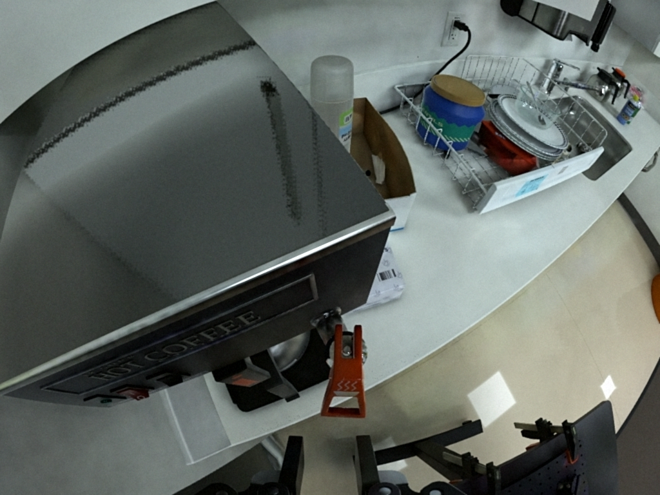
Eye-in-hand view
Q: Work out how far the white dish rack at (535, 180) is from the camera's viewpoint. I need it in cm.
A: I'd say 54.0 cm.
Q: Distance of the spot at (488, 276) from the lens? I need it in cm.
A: Close to 55.4 cm.
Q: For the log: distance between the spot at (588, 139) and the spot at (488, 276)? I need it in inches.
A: roughly 49.6 in
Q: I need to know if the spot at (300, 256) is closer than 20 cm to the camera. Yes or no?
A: yes
